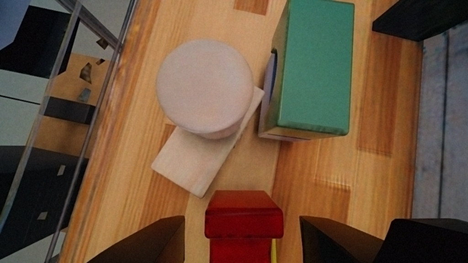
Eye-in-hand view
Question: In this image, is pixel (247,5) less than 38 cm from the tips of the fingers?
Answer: yep

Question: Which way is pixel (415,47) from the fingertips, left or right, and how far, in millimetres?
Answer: Just about 151 mm to the right.

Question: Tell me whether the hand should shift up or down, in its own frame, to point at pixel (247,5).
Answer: The gripper should go up.

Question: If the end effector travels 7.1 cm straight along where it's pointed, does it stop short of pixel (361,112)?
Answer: nope

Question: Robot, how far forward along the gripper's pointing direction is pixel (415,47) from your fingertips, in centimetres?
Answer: Something like 4.6 cm.

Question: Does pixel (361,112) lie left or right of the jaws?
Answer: Right.

